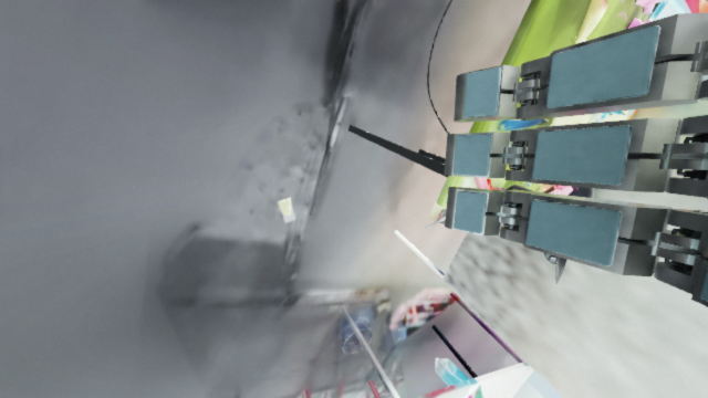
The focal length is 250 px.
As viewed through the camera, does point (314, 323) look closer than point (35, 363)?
No

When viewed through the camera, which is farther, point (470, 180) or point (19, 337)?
point (19, 337)

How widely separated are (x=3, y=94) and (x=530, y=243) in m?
1.342

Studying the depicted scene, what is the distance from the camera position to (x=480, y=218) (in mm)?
135

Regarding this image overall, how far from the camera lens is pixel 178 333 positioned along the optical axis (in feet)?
4.390

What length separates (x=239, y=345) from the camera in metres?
1.558

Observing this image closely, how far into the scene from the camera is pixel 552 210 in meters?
0.111

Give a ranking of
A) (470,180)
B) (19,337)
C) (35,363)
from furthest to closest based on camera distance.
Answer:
(35,363) → (19,337) → (470,180)

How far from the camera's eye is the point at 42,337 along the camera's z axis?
3.497ft

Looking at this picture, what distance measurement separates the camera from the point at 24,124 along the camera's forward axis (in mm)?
790

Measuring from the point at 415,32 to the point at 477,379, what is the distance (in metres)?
1.887

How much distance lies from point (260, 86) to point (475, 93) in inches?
42.51

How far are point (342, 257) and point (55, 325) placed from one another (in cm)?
133.6

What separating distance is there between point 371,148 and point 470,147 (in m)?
1.261

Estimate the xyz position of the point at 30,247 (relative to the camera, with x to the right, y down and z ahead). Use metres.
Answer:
(-1.201, 0.179, 0.923)

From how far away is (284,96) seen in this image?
42.45 inches

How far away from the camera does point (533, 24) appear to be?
49.5cm

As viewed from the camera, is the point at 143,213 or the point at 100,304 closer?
the point at 143,213

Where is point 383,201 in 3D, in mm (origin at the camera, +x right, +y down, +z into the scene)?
(185, 17, 1571)

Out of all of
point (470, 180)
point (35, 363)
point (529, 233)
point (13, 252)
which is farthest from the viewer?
point (35, 363)

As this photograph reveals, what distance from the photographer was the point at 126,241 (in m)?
1.050

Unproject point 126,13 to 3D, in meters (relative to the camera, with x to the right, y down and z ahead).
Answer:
(-0.718, -0.585, 0.785)

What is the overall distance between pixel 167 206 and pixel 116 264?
1.115 feet
